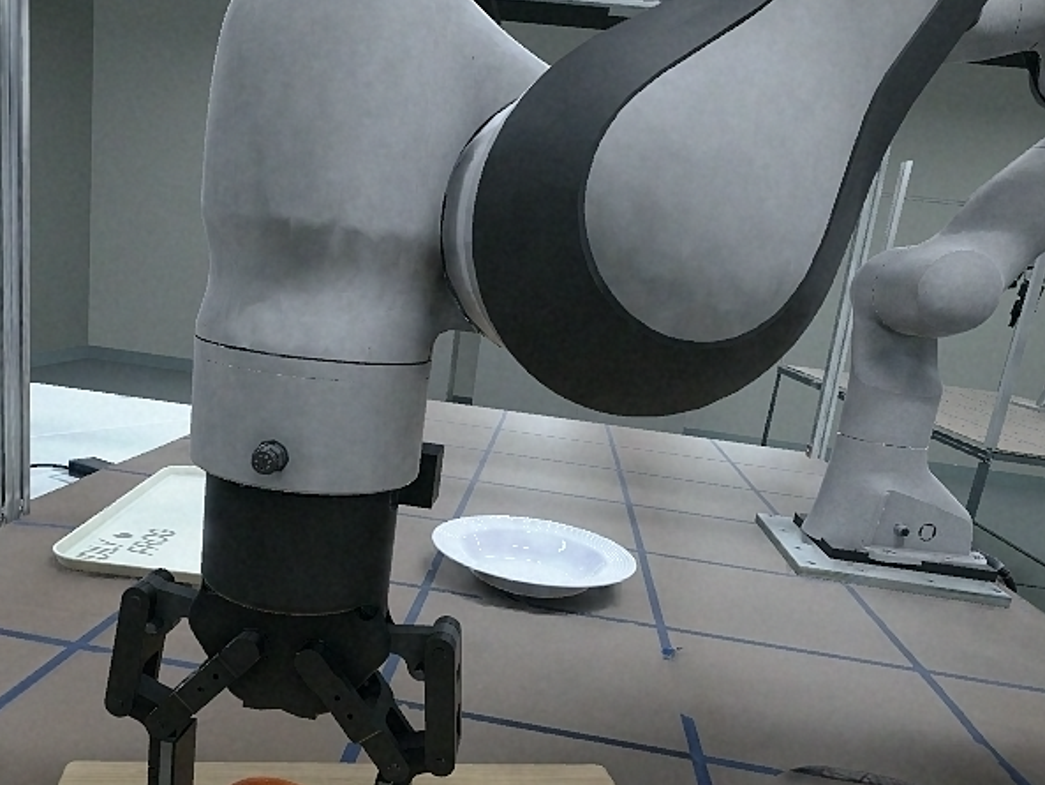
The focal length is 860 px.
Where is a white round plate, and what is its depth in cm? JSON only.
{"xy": [545, 556], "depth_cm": 99.5}
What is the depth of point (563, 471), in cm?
148.4
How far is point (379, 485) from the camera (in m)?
0.306
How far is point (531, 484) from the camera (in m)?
1.370
